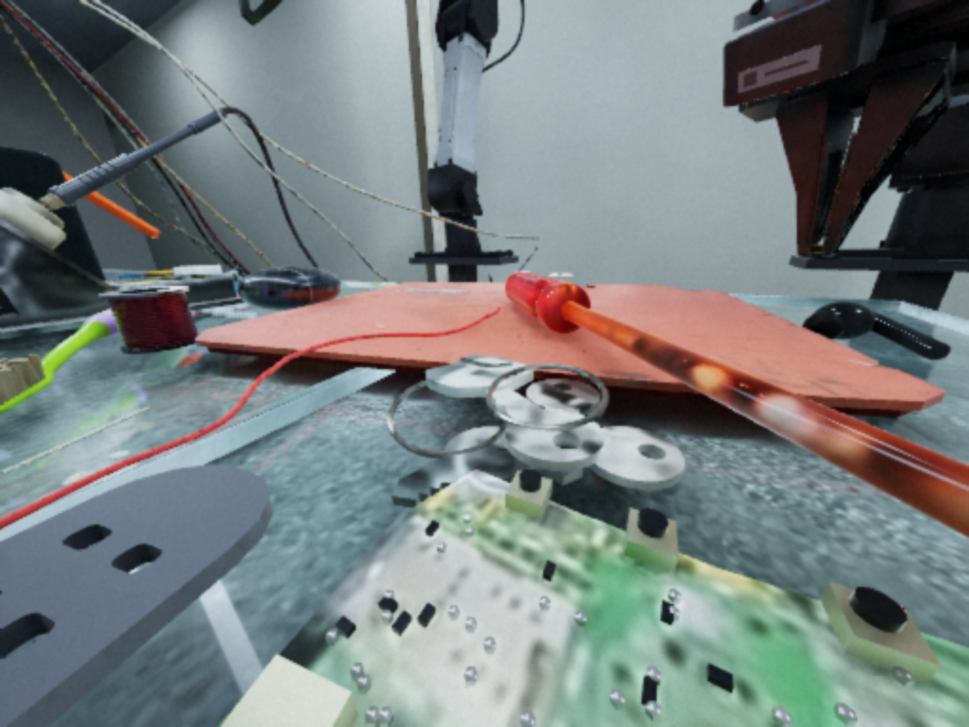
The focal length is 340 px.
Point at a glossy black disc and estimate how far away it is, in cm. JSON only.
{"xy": [292, 281], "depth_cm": 21.8}
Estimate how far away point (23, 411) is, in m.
0.117
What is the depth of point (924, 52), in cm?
13.7
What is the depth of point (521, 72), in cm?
111.4
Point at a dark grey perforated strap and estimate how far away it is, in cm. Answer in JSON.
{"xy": [106, 606], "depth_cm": 2.9}
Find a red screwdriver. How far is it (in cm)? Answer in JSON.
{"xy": [924, 474], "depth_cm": 3.6}
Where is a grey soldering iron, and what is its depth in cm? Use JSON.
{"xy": [72, 194], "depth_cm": 22.3}
